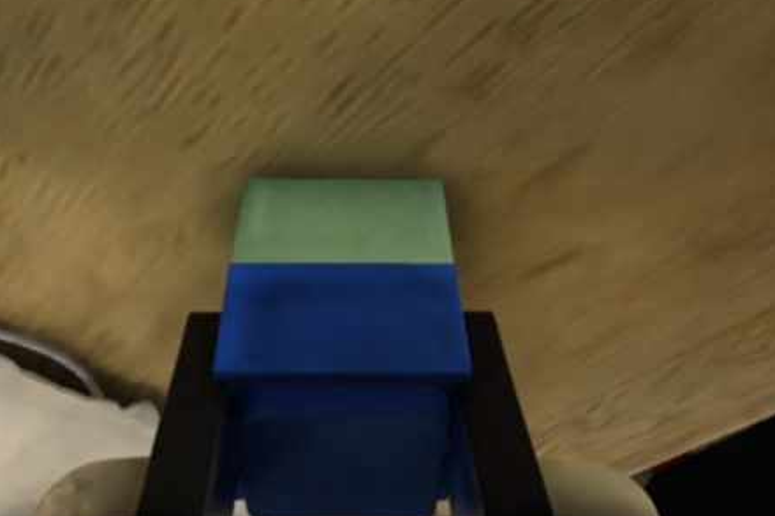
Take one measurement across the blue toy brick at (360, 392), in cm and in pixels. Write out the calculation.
Actual span ≈ 2.9 cm
Opposite edges: (227, 392), (455, 392)
Span in pixels = 455 − 227 = 228 px
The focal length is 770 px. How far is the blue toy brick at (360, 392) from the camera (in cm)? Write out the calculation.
Distance = focal length × actual span / span in pixels = 770 × 2.9 / 228 = 9.8 cm
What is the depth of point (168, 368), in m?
0.159
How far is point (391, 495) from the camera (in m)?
0.106
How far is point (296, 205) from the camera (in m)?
0.119
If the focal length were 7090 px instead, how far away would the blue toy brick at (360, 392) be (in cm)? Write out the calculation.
Distance = focal length × actual span / span in pixels = 7090 × 2.9 / 228 = 90.2 cm
